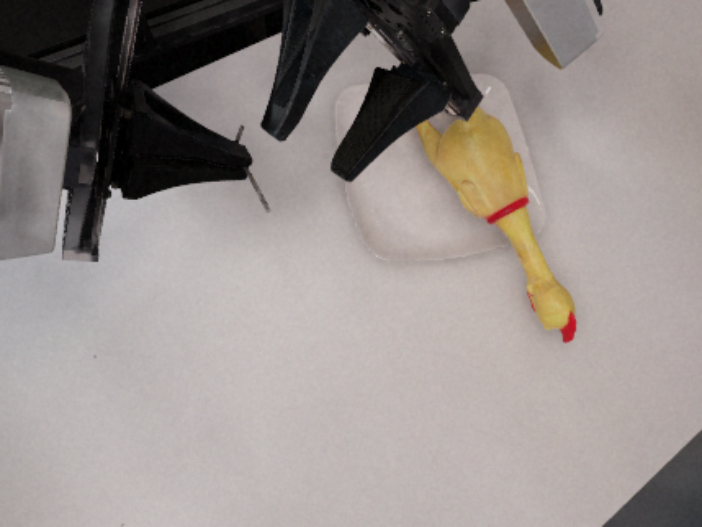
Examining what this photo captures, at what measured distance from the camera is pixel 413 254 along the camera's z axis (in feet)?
1.675

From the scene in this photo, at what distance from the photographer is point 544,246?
0.548 meters

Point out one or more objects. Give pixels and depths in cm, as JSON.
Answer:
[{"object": "yellow rubber chicken", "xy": [491, 193], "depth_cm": 49.0}]

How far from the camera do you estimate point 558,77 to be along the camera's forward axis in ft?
2.018

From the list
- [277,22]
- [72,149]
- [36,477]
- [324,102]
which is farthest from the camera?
[277,22]

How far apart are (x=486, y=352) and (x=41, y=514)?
468 millimetres

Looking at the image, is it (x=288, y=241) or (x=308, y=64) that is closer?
(x=308, y=64)

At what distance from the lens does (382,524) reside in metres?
0.453

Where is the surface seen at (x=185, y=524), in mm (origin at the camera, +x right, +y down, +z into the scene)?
(-158, 250, 438)

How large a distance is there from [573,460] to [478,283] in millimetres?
218

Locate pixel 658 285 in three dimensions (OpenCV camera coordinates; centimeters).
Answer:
(38.5, 2.8, 54.9)

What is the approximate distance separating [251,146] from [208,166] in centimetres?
28.6

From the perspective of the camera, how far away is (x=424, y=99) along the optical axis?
24.6 cm

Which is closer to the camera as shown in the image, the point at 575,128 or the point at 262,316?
the point at 262,316

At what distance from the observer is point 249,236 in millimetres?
516

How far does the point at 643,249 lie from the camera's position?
560mm

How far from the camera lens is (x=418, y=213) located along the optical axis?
537 mm

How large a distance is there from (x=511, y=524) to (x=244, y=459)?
28.4 cm
